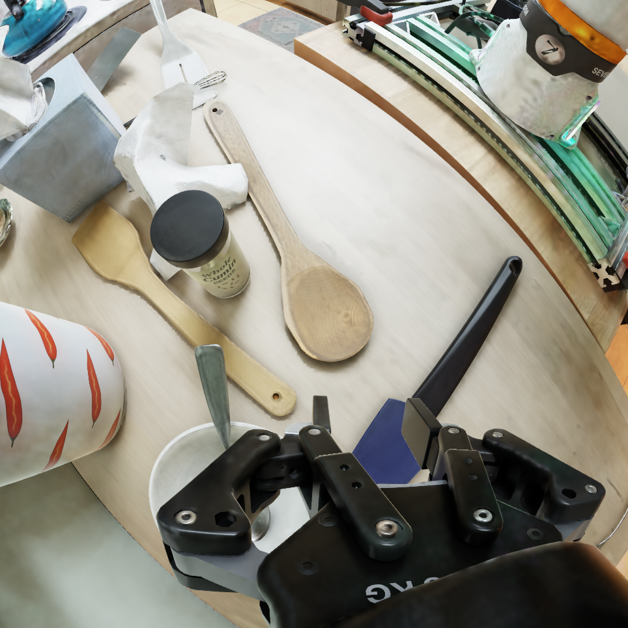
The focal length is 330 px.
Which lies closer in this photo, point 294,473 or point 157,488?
point 294,473

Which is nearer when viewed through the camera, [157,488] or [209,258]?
[209,258]

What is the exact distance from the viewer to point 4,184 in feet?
0.609

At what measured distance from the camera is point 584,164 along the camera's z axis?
1.003ft

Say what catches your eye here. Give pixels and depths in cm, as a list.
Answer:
- tissue box (85, 133): 21.7 cm
- wooden spatula (103, 238): 29.2 cm
- wooden spoon (338, 333): 28.1 cm
- crumpled white tissue (158, 169): 24.7 cm

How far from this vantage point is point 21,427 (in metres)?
0.130

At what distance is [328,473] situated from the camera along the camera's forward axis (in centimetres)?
8.4

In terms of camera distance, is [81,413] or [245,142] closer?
[81,413]

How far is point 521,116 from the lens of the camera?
0.277m

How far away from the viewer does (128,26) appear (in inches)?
17.38

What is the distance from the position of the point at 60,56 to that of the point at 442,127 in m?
0.764

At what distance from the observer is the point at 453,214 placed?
31.2 cm

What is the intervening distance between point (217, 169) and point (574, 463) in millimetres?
522

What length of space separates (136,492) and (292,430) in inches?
9.77

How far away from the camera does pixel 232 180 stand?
0.286 meters

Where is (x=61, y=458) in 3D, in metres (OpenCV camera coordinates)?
(-0.195, 0.111, 0.180)

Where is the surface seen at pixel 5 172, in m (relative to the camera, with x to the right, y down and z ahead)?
(-0.275, -0.128, 0.177)

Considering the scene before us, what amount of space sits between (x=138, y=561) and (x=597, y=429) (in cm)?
54.3
